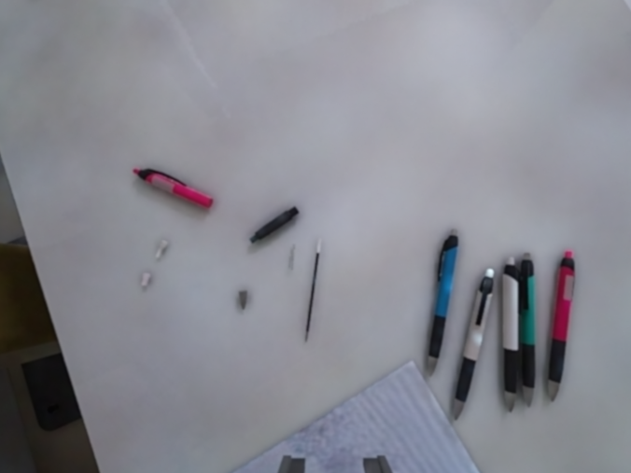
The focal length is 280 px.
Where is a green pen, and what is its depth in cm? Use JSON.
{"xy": [527, 379], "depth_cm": 25.3}
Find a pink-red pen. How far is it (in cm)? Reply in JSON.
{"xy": [553, 374], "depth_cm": 25.4}
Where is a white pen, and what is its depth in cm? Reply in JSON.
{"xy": [463, 374], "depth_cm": 25.4}
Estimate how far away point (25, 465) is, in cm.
49.8
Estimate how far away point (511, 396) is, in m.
0.252
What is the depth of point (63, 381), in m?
0.636
